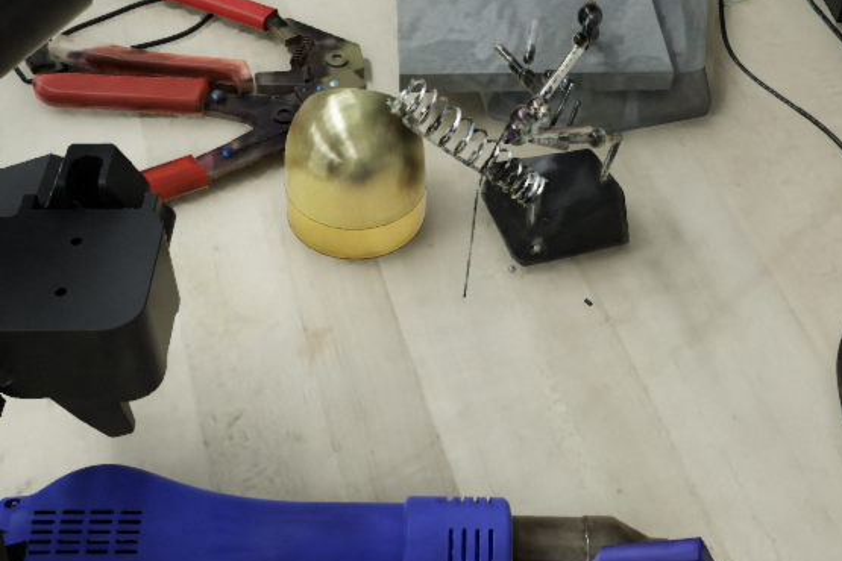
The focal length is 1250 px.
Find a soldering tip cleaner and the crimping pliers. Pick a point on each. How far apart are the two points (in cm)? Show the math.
Soldering tip cleaner: at (334, 197), depth ≈ 55.1 cm
Crimping pliers: at (333, 52), depth ≈ 66.9 cm
Gap in the image plane ≈ 8.3 cm
Depth gap = 66.9 - 55.1 = 11.8 cm
Straight-line distance = sqrt(gap in the image plane^2 + depth gap^2) = sqrt(8.3^2 + 11.8^2) = 14.4 cm
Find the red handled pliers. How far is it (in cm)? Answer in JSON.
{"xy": [166, 175], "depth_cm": 59.3}
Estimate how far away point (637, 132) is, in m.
0.653
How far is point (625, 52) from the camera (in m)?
0.638
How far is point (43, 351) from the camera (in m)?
0.337
